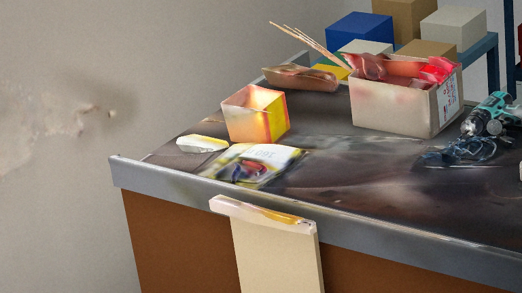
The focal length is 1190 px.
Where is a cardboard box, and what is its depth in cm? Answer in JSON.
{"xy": [408, 120], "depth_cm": 254.5}
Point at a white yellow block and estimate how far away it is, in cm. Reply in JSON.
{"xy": [201, 146], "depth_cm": 260.5}
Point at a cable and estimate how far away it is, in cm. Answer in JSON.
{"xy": [444, 156], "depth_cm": 242.3}
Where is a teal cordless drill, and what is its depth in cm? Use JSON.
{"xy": [504, 110], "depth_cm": 252.3}
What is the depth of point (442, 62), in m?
2.552
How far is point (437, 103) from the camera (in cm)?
252.5
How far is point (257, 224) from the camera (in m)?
2.323
